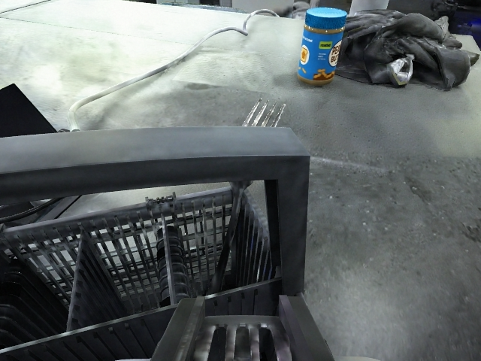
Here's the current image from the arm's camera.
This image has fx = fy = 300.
<question>Is the gripper to the left of the black power cord seen at column 2, row 221 in the image? (yes/no)</question>
<answer>No</answer>
<question>How far in front of the end effector tip, along its axis, is the silver fork seen at column 236, row 207?</question>
<answer>11.4 cm</answer>
<question>The gripper needs to line up with the silver fork seen at column 236, row 207; what side-to-side move does that take?</question>
<answer>0.3 cm to the left</answer>
<question>Is the grey cutlery basket seen at column 48, row 325 leftward or rightward of the gripper?</question>
<answer>Left</answer>
<question>From the fingertips, how far forward (along the gripper axis) is the grey cutlery basket seen at column 48, row 325?</question>
<answer>11.9 cm</answer>
<question>how much further does the gripper need to advance to be level with the black power cord seen at column 2, row 221</question>
<answer>22.8 cm</answer>
